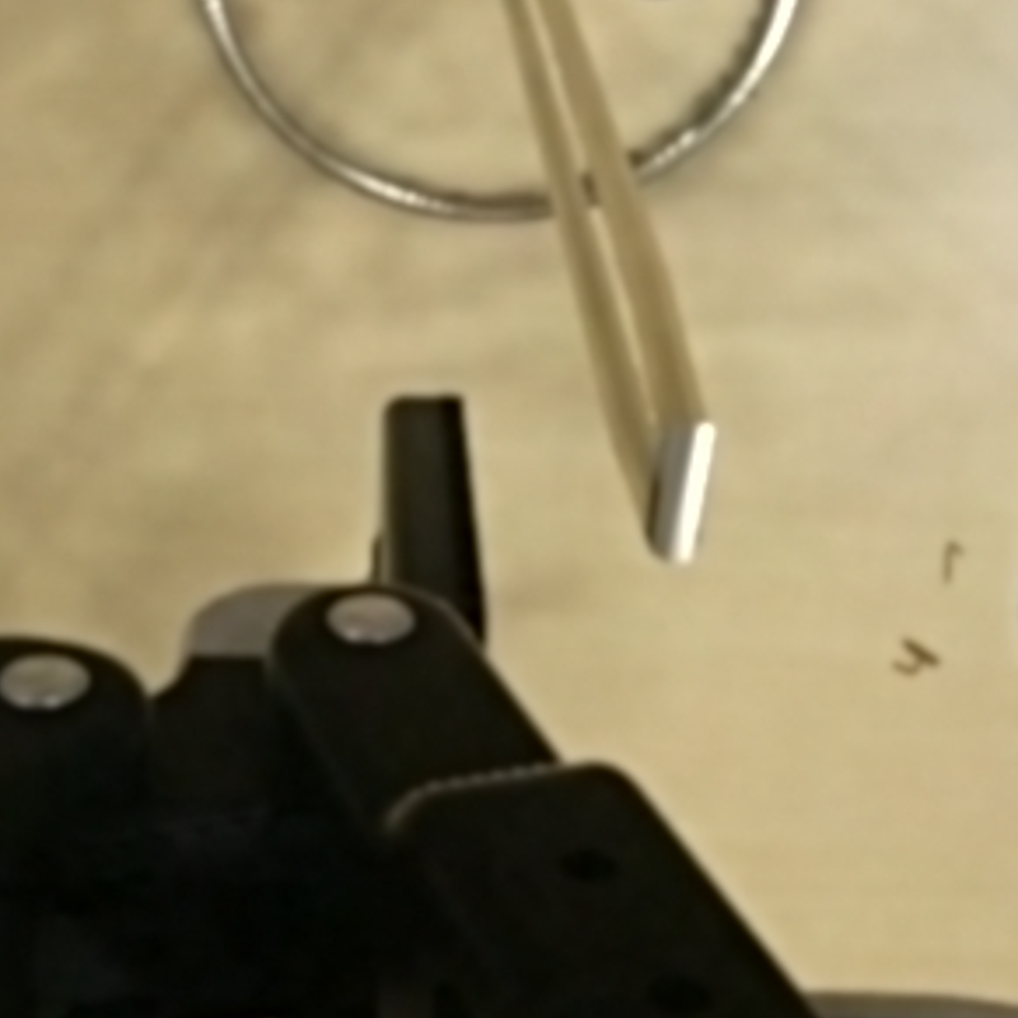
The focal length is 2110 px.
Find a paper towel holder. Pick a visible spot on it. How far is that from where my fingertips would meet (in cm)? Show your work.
Where the fingertips would meet: pixel (741, 493), depth ≈ 17.1 cm
Paper towel holder: pixel (673, 512), depth ≈ 19.7 cm
Ahead = object depth - fingertip depth = 19.7 - 17.1 = 2.6 cm
Right of the fingertips ≈ -0.2 cm
Down from the fingertips ≈ 0.5 cm
Distance = √(ahead² + right² + down²) = √(2.6² + (-0.2)² + 0.5²) = 2.7 cm
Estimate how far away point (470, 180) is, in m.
0.482
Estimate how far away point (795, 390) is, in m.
0.502
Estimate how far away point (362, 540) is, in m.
0.520
